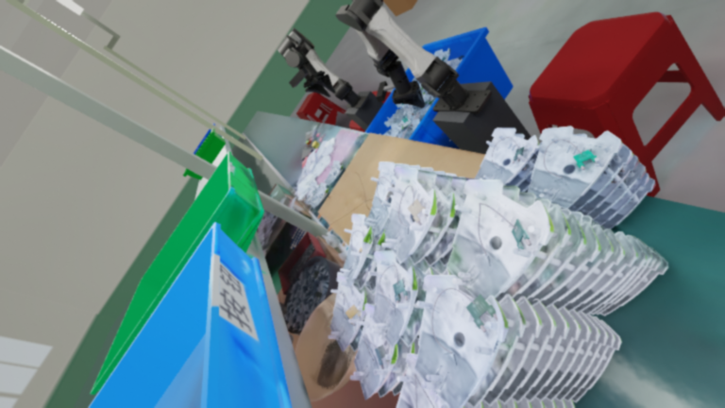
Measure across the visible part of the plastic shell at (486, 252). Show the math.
Actual size ≈ 10.1 cm
Opposite edges: (467, 290), (513, 200)
Size in the image = √((513 - 467)² + (290 - 200)²) = 101 px
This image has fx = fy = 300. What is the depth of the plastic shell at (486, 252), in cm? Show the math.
Distance from the camera = focal length · actual size / size in the image = 300 · 10.1 / 101 = 30.0 cm
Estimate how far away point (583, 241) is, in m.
0.26
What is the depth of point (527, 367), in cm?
29.8
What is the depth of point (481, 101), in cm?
82.4
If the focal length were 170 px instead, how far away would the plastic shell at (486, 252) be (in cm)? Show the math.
Distance from the camera = focal length · actual size / size in the image = 170 · 10.1 / 101 = 17.0 cm
